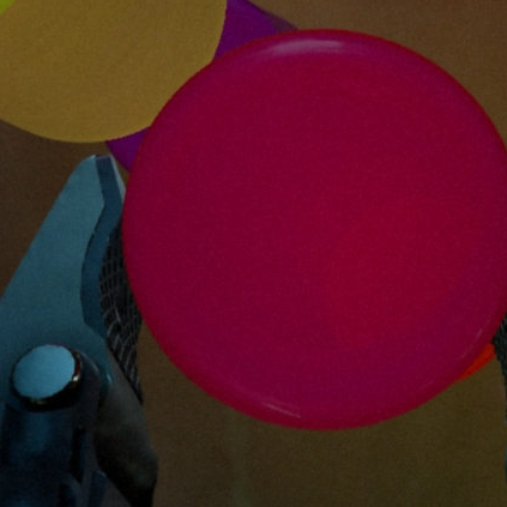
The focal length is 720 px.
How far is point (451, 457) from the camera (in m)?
0.295
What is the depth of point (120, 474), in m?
0.098
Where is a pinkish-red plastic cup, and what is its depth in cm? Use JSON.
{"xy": [317, 175], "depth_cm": 9.5}
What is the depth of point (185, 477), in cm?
29.5
